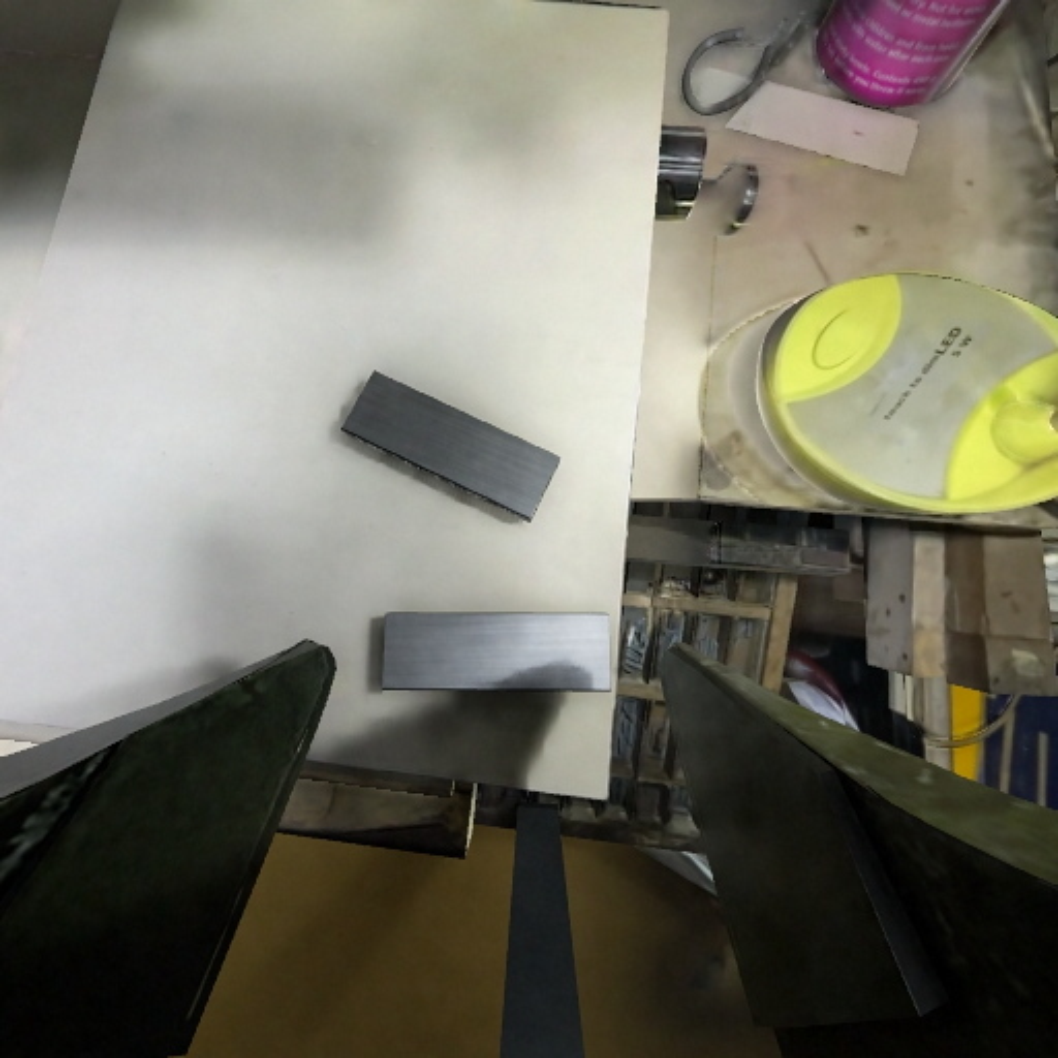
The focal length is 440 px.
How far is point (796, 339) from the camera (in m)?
0.249
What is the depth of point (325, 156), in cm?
16.5
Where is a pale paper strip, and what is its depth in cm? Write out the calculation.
Location: (854, 141)
Edges: (745, 103), (911, 148)
Apparent size = √((911 − 745)² + (148 − 103)²) = 172 px
Physical size ≈ 11.5 cm
Depth = focal length × physical size ÷ apparent size = 440 × 11.5 ÷ 172 = 29.4 cm
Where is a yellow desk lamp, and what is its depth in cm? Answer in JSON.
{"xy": [947, 434], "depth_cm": 23.9}
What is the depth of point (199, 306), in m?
0.157
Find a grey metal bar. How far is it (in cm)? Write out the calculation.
Location: (511, 649)
Edges: (384, 651), (609, 651)
Apparent size = 609 − 384 = 225 px
Physical size ≈ 6.9 cm
Depth = focal length × physical size ÷ apparent size = 440 × 6.9 ÷ 225 = 13.5 cm
